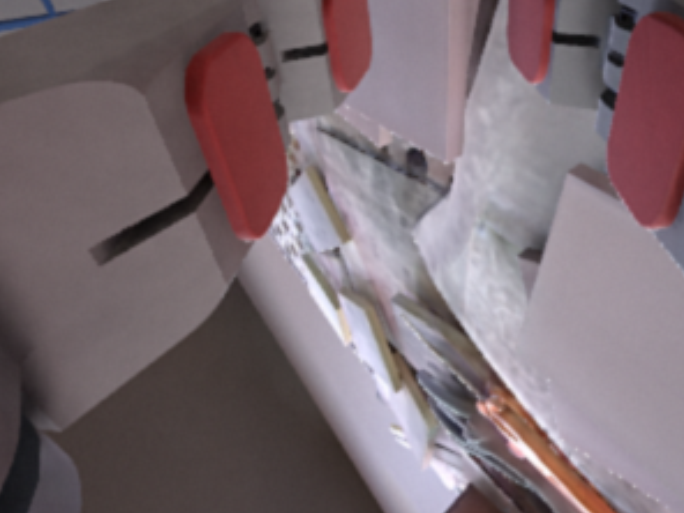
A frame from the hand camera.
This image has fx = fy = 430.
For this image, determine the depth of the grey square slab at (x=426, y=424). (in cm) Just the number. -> 53.5
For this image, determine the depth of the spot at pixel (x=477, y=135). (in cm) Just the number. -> 20.5
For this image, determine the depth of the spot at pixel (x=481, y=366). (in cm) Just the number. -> 37.1
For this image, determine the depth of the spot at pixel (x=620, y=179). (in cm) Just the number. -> 6.5
